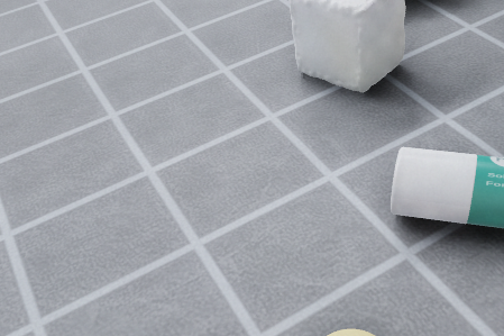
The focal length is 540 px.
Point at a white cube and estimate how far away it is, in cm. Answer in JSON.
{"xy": [367, 18], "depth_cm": 17.3}
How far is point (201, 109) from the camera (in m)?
0.201
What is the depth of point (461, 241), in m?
0.150
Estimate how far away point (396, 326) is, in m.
0.135
